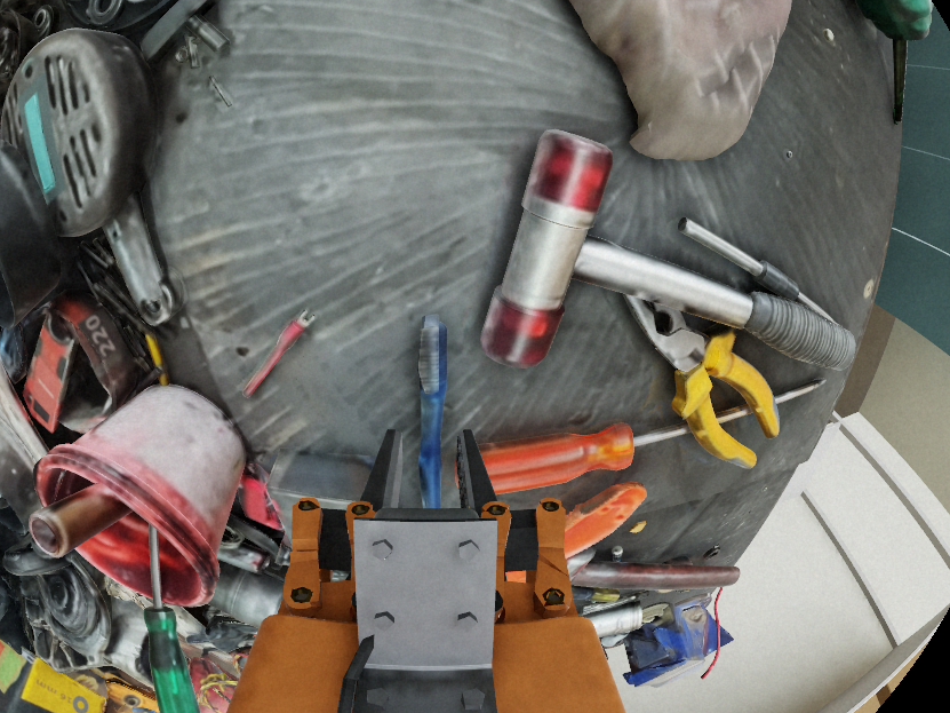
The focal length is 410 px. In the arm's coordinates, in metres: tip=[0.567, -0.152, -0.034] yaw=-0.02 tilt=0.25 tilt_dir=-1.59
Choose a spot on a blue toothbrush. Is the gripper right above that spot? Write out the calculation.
Blue toothbrush: pixel (430, 492)
Spot straight below the gripper: (429, 430)
Error right in the picture: about 0.000 m
Error up in the picture: about -0.052 m
Picture right, in the arm's axes = (cos(yaw), sin(yaw)) = (cos(-0.02), sin(-0.02)) = (1.000, -0.020)
Picture up, in the arm's axes = (-sin(yaw), cos(yaw)) = (0.020, 1.000)
Move = error right * picture right + error up * picture up = 0.000 * (1.000, -0.020) + (-0.052) * (0.020, 1.000) = (-0.001, -0.052) m
Goal = tip + move = (0.567, -0.152) + (-0.001, -0.052) = (0.566, -0.204) m
Length of the move = sqrt((-0.001)^2 + (-0.052)^2) = 0.052 m
Lined up (within 0.02 m)? 0.052 >= 0.02, so no
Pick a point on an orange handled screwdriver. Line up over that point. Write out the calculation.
Orange handled screwdriver: pixel (529, 467)
Spot straight below the gripper: (429, 430)
Error right in the picture: about 0.054 m
Error up in the picture: about -0.018 m
Picture right, in the arm's axes = (cos(yaw), sin(yaw)) = (cos(-0.02), sin(-0.02)) = (1.000, -0.020)
Picture up, in the arm's axes = (-sin(yaw), cos(yaw)) = (0.020, 1.000)
Move = error right * picture right + error up * picture up = 0.054 * (1.000, -0.020) + (-0.018) * (0.020, 1.000) = (0.054, -0.019) m
Goal = tip + move = (0.567, -0.152) + (0.054, -0.019) = (0.621, -0.171) m
Length of the move = sqrt(0.054^2 + (-0.019)^2) = 0.057 m
Lined up before moving (within 0.02 m)? 0.057 >= 0.02, so no
